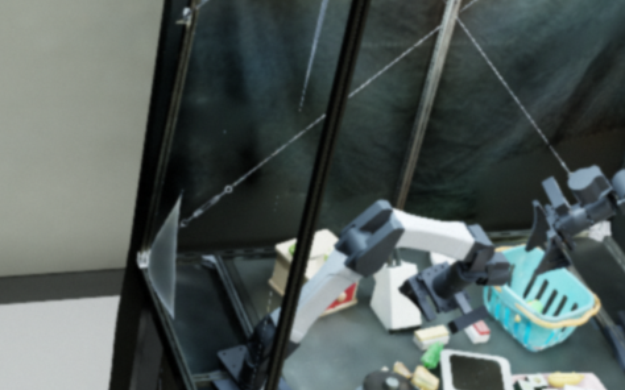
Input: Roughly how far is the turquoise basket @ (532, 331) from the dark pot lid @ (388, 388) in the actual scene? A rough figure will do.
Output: 42 cm.
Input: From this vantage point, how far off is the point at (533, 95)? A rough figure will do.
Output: 318 cm.
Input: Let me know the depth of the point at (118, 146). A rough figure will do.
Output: 382 cm.
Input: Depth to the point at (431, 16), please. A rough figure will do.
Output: 294 cm.
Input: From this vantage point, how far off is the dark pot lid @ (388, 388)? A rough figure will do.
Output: 279 cm.
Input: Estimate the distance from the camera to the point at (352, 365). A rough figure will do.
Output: 294 cm.
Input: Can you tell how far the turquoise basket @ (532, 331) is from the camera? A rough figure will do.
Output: 304 cm.
